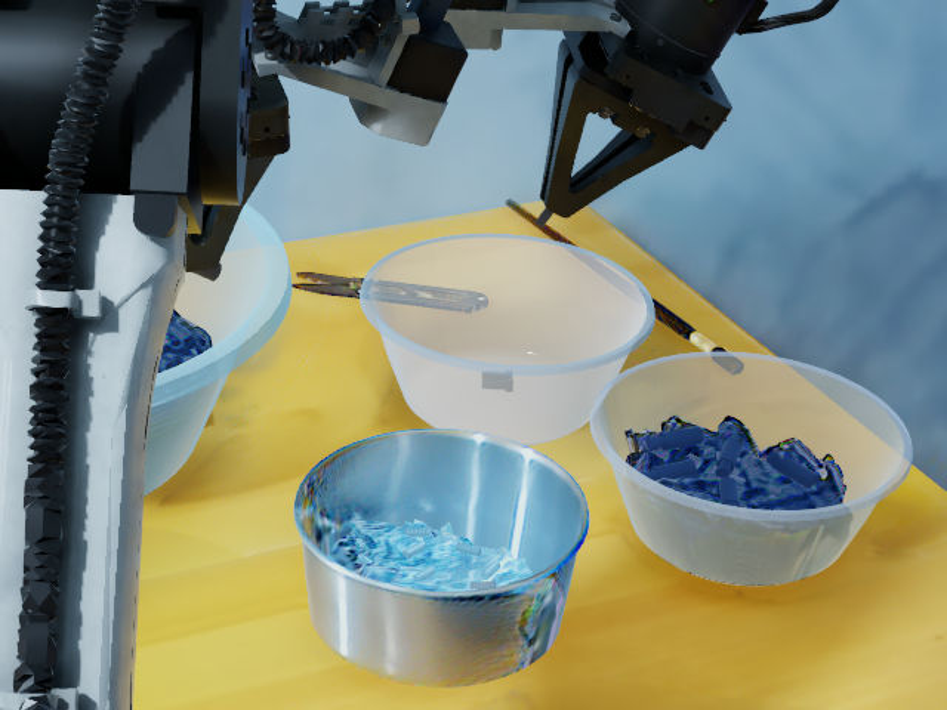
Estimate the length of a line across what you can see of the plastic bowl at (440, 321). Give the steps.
True span ≈ 13.2 cm
Opposite edges: (362, 309), (625, 358)
Apparent span = √((625 − 362)² + (358 − 309)²) = 268 px
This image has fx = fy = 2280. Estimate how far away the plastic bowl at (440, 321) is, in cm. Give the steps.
Depth = focal length × true span ÷ apparent span = 2280 × 13.2 ÷ 268 = 112.3 cm
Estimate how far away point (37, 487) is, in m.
0.583
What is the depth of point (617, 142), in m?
1.138
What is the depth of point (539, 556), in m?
1.024
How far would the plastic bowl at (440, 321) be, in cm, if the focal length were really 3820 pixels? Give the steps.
Depth = focal length × true span ÷ apparent span = 3820 × 13.2 ÷ 268 = 188.1 cm
